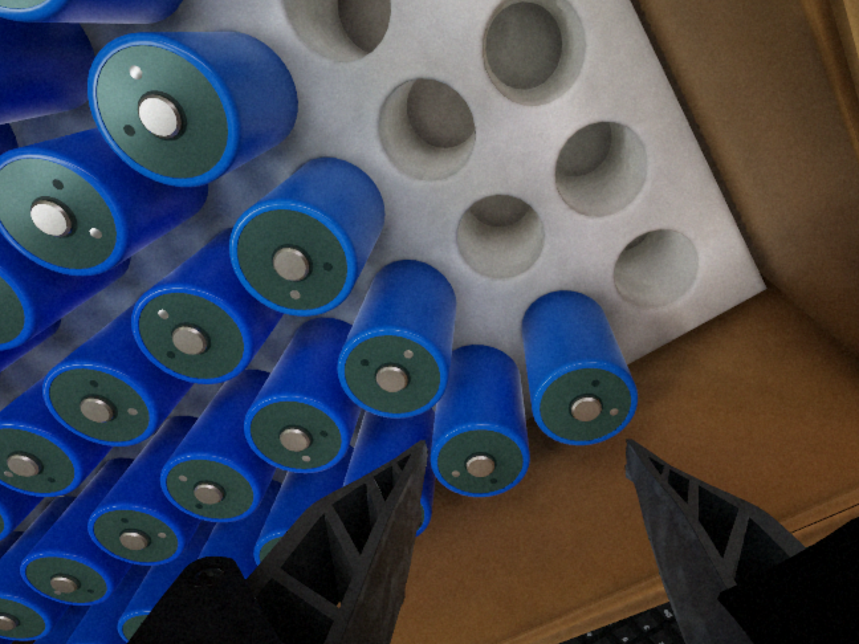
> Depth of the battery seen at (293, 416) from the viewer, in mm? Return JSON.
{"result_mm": 200}
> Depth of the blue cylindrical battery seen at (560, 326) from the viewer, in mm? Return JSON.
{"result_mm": 214}
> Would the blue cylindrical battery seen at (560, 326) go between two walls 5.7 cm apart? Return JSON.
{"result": true}
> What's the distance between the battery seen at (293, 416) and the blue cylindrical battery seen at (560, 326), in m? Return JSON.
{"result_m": 0.108}
